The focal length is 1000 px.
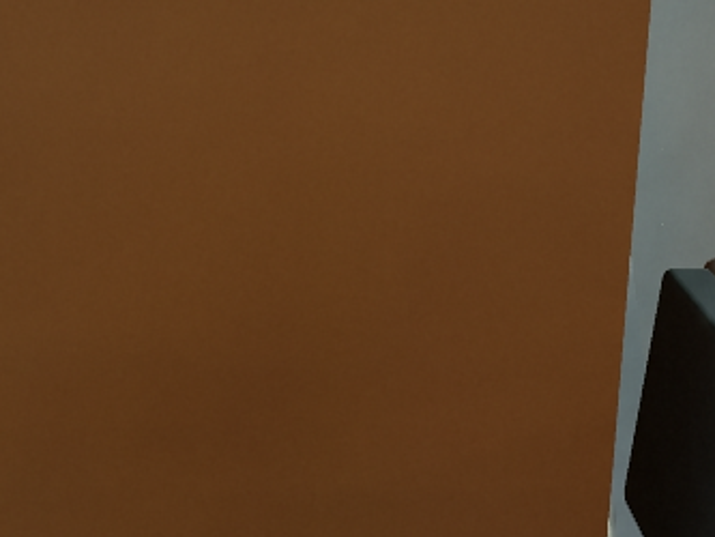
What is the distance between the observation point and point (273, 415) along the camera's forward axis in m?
0.062

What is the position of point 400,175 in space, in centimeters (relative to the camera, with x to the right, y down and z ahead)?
(0.2, -0.5, 5.9)

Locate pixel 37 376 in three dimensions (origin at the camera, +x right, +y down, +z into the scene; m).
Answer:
(-0.020, 0.007, 0.061)

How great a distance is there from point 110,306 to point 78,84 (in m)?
0.013

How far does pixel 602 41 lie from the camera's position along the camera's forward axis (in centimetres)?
5.8

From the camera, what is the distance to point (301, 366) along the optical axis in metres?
0.062

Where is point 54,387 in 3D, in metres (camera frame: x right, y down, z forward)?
(-0.019, 0.007, 0.061)

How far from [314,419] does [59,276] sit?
18 mm

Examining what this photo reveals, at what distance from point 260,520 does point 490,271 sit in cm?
2.2

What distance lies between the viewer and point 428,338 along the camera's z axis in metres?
0.062

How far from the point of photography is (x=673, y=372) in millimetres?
76

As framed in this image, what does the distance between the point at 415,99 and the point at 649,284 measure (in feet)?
1.621

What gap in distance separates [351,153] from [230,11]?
1.1 cm

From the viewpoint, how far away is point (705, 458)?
0.071 meters

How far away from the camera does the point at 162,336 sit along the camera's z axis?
0.198 ft

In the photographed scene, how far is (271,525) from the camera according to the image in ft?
0.211

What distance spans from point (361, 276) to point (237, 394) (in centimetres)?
1.1

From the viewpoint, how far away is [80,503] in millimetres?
63
